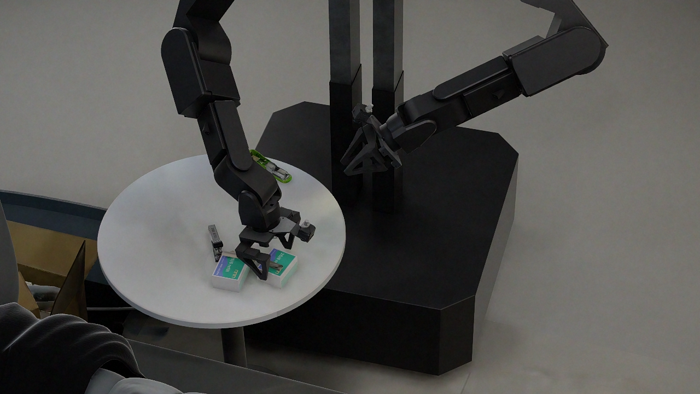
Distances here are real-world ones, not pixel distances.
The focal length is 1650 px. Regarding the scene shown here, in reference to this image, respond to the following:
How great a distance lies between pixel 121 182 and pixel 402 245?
914 mm

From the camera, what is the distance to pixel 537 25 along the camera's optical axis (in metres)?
4.67

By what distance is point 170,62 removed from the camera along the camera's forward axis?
314.4cm

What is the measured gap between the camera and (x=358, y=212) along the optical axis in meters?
3.74

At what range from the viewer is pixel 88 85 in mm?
4524

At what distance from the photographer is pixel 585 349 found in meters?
3.76

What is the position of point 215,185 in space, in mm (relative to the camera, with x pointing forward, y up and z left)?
(3410, 23, 277)

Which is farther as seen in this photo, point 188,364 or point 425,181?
point 425,181

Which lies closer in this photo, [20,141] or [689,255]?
[689,255]

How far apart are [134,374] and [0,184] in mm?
1797

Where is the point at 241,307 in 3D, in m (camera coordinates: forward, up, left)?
(3.150, -0.210, 0.206)

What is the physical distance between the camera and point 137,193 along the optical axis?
11.136ft

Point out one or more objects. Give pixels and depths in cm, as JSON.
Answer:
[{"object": "black stapler", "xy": [218, 246], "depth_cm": 322.1}, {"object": "open staple box", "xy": [231, 272], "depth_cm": 317.2}]

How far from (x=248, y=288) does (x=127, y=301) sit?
23.3 cm

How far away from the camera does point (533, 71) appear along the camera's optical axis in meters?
3.06

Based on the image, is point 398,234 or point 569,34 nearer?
point 569,34

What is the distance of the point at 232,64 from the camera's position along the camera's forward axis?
15.011 ft

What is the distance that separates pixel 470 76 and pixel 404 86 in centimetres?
139.4
